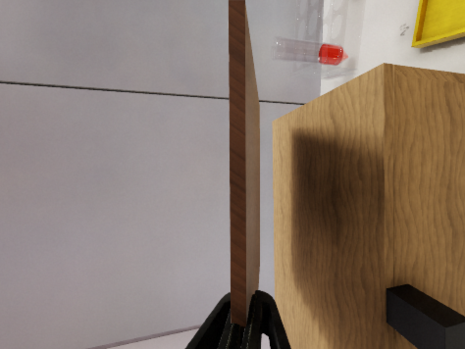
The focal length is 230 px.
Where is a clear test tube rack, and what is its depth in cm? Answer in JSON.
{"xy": [349, 5], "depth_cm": 34.2}
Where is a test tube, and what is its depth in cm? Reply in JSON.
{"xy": [300, 46], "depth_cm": 31.0}
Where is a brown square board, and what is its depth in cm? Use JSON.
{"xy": [242, 263], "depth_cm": 7.3}
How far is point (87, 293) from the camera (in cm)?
36.2
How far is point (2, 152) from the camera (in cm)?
31.7
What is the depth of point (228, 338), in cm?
6.6
